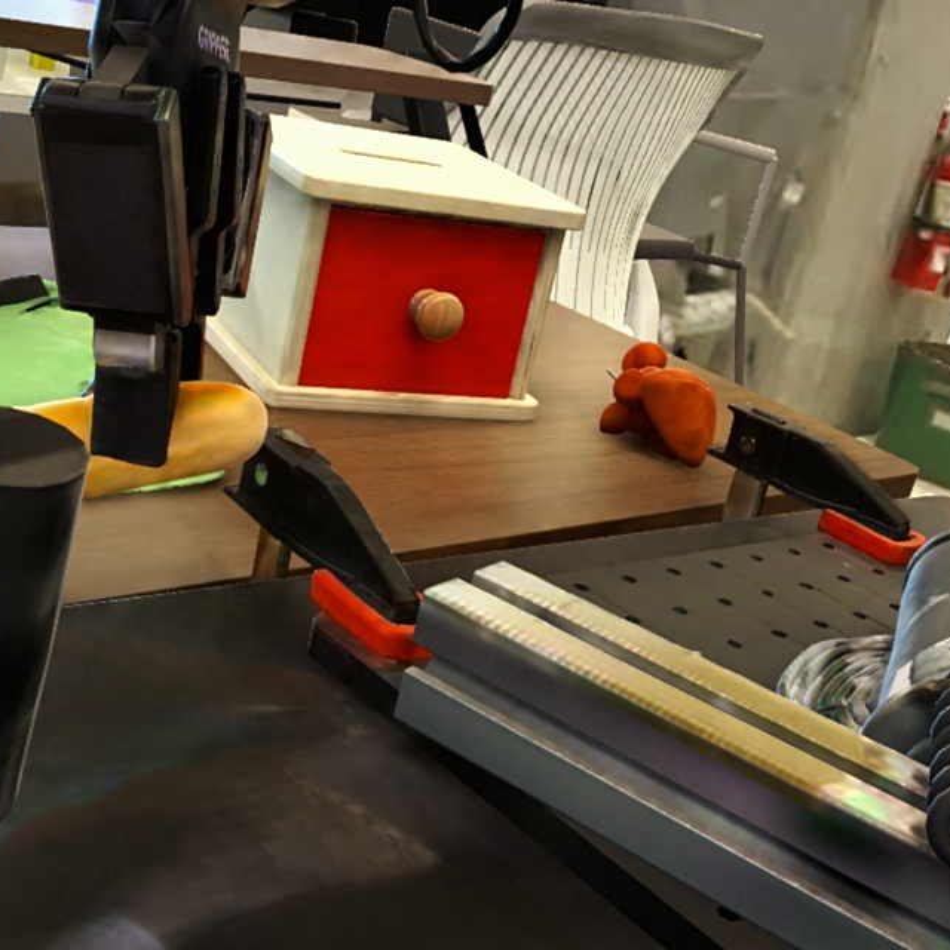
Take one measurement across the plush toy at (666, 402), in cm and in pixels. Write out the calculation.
Physical span ≈ 5.6 cm
Endpoints: (614, 382), (716, 422)
Span in the image = √((716 − 614)² + (422 − 382)²) = 110 px
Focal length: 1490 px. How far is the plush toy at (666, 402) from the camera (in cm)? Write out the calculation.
Depth = focal length × physical span / span in the image = 1490 × 5.6 / 110 = 75.9 cm
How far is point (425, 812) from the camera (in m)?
0.387
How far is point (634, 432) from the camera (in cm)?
77.3
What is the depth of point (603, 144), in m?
1.621
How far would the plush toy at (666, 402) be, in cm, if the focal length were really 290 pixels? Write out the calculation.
Depth = focal length × physical span / span in the image = 290 × 5.6 / 110 = 14.8 cm
